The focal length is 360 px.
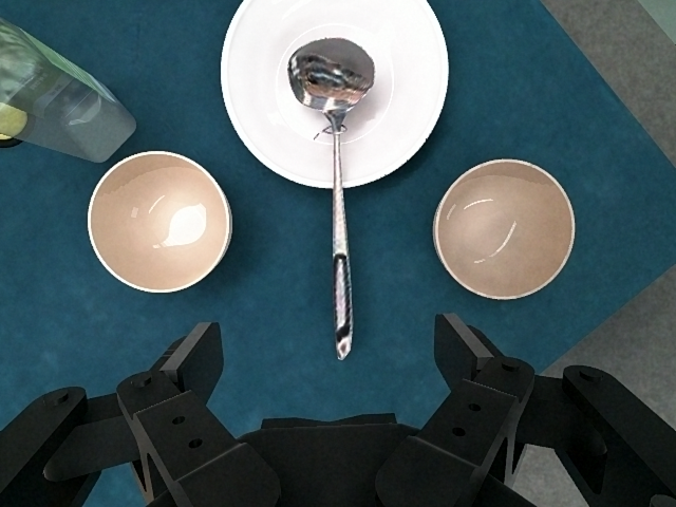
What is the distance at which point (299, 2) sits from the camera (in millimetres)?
336

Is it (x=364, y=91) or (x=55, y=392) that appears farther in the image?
(x=364, y=91)

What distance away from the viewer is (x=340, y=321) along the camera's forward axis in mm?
329

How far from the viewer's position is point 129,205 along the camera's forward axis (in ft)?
1.099

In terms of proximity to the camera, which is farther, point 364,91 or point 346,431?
point 364,91

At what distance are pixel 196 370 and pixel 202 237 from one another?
10.35 inches

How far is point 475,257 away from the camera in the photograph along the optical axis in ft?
1.181

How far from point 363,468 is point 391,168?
0.286 metres

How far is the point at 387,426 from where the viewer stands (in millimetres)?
80

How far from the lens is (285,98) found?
35.0 centimetres

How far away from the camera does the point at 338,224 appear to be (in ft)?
1.060

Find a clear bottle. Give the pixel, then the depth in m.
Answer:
(58, 113), 0.269 m

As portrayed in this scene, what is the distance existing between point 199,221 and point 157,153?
0.080 metres

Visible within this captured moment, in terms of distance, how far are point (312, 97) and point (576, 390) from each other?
318 millimetres

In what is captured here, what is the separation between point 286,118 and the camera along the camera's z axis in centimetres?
35.1

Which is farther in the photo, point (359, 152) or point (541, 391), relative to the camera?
point (359, 152)

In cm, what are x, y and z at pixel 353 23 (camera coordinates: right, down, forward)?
(1.5, -22.1, 34.7)

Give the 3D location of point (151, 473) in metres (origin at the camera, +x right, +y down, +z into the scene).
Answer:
(-0.040, 0.047, 0.077)

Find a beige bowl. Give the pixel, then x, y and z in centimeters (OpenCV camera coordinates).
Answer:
[509, 243], at (17.0, -1.0, 35.7)

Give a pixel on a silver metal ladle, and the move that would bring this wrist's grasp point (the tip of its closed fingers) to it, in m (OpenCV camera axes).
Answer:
(326, 89), offset (-0.007, -0.192, 0.198)
